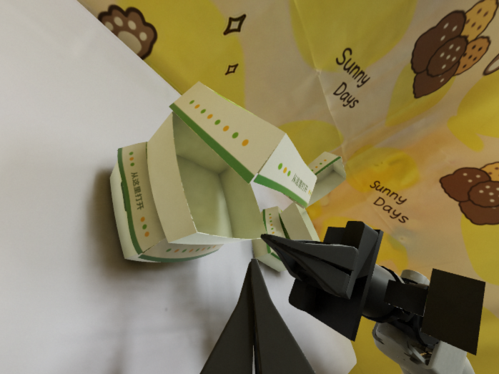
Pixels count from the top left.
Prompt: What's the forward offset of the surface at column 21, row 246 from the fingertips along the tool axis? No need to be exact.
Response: around 0.02m

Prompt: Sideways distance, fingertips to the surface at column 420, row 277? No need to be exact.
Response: 0.21m right

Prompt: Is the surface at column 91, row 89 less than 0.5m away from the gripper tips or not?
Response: yes

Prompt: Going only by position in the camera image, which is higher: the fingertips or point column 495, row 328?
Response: the fingertips

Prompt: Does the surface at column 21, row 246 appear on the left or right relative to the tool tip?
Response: left

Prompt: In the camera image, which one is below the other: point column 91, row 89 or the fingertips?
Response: the fingertips

